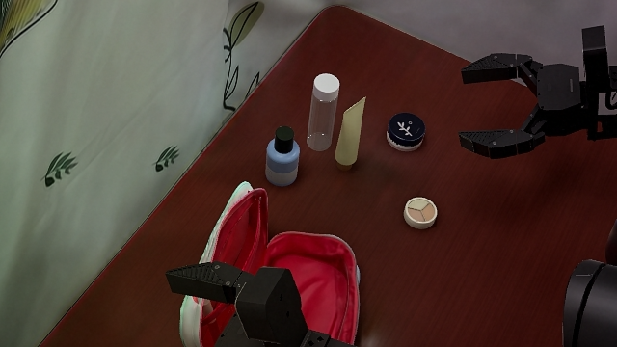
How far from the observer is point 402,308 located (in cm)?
115.4

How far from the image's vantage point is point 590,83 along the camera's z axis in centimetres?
111.6

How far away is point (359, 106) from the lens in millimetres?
1195

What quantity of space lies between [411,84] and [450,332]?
43.2 centimetres

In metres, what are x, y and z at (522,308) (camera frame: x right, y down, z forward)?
(0.281, 0.179, 1.167)

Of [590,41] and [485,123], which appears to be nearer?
[590,41]

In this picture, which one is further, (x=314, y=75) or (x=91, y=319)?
(x=314, y=75)

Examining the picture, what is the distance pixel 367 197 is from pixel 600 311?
629 millimetres

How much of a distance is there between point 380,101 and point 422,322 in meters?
0.38

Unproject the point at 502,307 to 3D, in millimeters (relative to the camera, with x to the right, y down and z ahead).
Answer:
(256, 177, 1166)

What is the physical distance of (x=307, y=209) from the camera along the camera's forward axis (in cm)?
123.7

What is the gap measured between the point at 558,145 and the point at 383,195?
11.61 inches

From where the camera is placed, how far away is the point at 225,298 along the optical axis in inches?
33.50

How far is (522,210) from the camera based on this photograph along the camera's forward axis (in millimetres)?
1265

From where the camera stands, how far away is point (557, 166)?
131.9cm

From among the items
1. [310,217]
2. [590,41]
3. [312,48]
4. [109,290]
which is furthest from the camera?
[312,48]

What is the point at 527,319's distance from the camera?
115.8cm
